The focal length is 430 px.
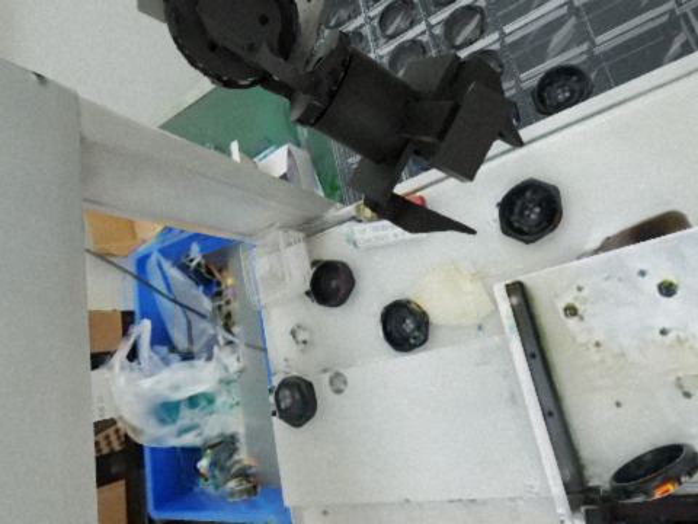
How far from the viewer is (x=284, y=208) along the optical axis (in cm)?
44.3

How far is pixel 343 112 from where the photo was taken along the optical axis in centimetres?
26.1

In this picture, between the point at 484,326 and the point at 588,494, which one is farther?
the point at 484,326

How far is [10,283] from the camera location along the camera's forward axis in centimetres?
21.0

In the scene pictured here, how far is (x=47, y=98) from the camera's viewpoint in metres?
0.25

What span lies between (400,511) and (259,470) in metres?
0.28

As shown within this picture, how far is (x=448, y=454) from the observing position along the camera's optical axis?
0.36m

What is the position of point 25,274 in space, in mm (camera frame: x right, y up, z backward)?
(-158, -6, -216)

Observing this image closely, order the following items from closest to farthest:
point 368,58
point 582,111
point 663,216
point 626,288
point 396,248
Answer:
point 368,58, point 626,288, point 663,216, point 582,111, point 396,248

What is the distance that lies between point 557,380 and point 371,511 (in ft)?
0.74

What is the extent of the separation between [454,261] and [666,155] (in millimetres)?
180

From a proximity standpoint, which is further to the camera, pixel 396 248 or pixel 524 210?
pixel 396 248

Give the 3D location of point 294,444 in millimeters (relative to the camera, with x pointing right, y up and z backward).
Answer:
(-55, -186, -443)

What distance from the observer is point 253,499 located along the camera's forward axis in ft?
2.02

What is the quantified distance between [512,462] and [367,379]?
0.14 metres

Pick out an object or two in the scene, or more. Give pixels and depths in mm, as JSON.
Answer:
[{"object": "round black housing", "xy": [541, 204], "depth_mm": 357}, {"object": "crumpled clear plastic bag", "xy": [175, 393], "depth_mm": 655}]

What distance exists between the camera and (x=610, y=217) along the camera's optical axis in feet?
1.09

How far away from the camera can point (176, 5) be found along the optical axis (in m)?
0.21
